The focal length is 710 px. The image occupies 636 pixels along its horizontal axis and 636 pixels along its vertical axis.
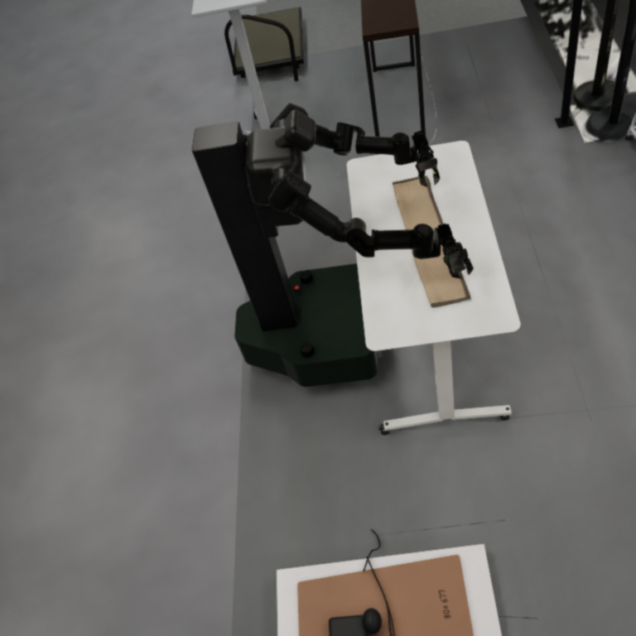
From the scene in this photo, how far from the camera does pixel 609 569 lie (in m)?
2.864

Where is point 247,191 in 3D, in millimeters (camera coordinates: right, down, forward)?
(-283, -504, 2837)

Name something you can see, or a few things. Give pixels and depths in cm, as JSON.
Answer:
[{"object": "white rectangular slab", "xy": [480, 615], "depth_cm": 274.5}]

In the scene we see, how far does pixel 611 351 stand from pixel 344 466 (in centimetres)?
143.6

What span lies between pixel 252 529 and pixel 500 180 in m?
2.590

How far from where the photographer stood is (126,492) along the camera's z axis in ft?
11.354

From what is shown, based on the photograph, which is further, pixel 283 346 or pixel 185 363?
pixel 185 363

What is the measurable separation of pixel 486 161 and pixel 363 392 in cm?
187.3

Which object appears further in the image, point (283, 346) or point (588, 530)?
point (283, 346)

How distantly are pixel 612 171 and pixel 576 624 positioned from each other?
8.864 feet

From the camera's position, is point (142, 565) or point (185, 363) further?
point (185, 363)

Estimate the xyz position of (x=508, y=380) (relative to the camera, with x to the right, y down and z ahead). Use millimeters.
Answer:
(935, 308, 3497)

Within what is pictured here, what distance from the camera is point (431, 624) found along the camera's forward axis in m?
2.745

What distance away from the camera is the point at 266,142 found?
2758 mm

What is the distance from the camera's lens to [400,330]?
281.0cm

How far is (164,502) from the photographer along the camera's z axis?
339.2cm

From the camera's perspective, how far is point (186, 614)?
3.036m

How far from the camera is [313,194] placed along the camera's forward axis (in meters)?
4.625
